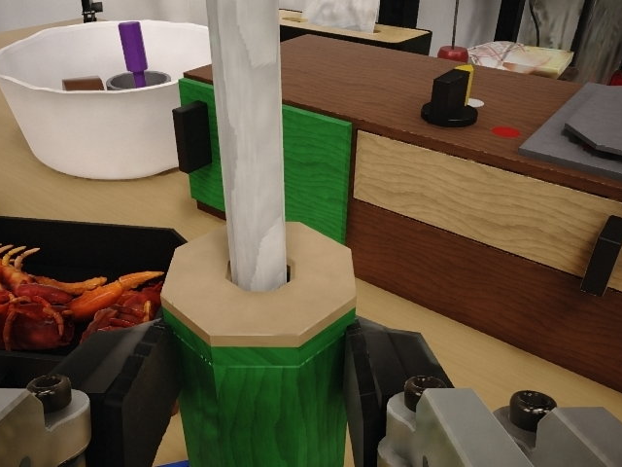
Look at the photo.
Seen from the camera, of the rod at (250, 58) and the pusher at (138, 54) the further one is the pusher.
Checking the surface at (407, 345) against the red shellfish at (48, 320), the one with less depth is the surface at (407, 345).
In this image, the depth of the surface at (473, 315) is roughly 33.4 cm.
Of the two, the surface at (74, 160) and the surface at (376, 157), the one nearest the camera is the surface at (376, 157).
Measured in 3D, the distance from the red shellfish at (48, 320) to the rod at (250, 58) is 25.3 cm.
